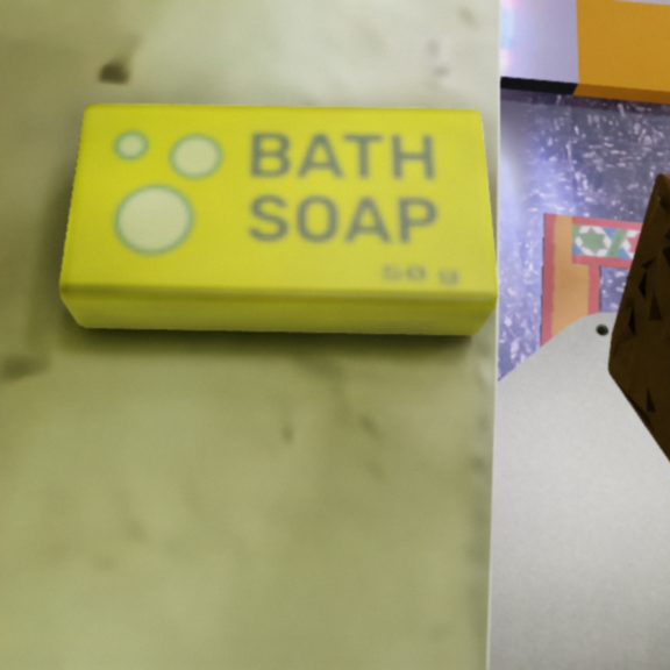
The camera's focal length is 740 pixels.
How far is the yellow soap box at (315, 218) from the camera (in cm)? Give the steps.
Real size ≈ 6.8 cm
Edge pixels: (68, 214), (492, 222)
Apparent size = √((492 − 68)² + (222 − 214)²) = 424 px
Distance = focal length × real size / apparent size = 740 × 6.8 / 424 = 11.9 cm
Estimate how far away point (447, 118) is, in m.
0.12
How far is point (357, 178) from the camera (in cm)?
12.0
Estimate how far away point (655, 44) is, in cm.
132.3
